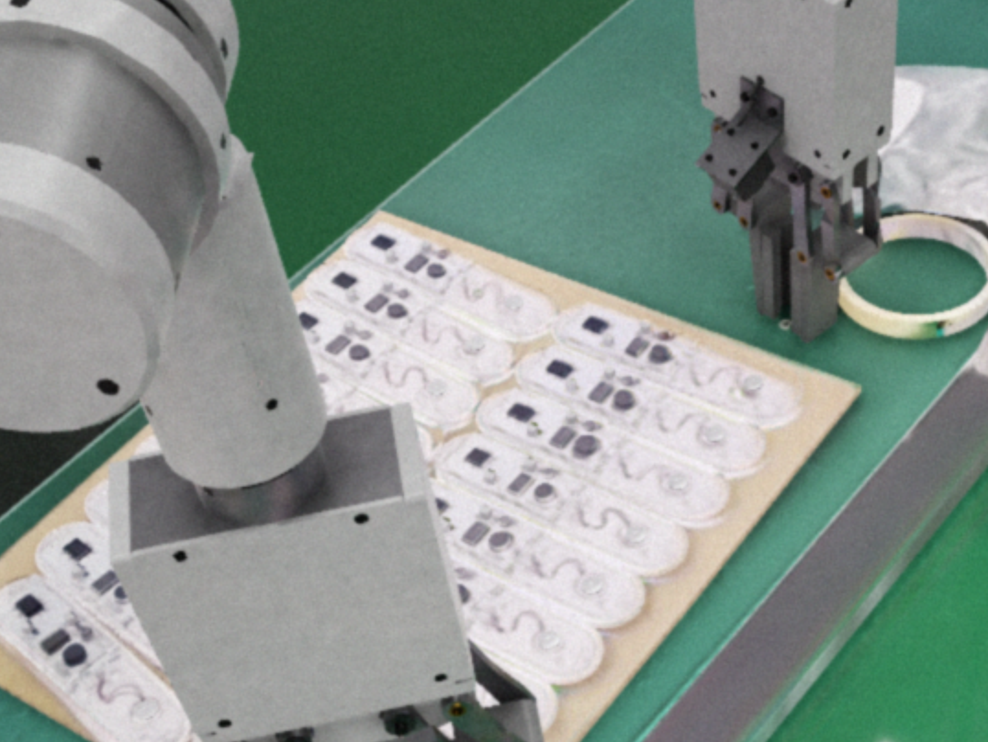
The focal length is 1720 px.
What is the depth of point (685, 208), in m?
0.991
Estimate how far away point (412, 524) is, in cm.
48.7
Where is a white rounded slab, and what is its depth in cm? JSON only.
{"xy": [81, 667], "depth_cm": 79.9}
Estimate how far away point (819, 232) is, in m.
0.859
